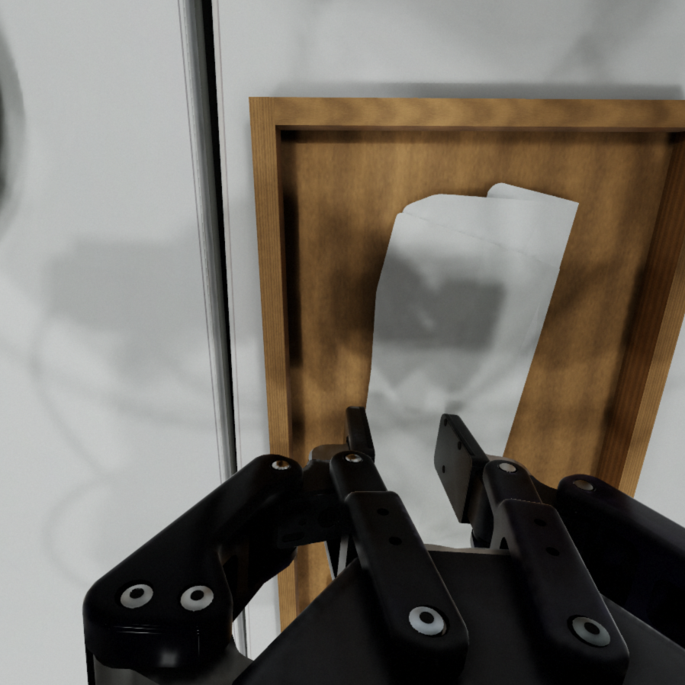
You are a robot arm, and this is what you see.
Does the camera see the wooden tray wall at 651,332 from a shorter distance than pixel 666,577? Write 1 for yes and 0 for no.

0

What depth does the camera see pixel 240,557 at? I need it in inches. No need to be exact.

4 inches.

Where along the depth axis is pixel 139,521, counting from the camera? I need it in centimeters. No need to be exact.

23 centimeters.

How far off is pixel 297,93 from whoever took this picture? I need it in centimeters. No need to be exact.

17 centimeters.

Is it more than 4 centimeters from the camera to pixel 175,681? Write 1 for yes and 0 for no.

1

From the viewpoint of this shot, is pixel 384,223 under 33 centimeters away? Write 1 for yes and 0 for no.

1

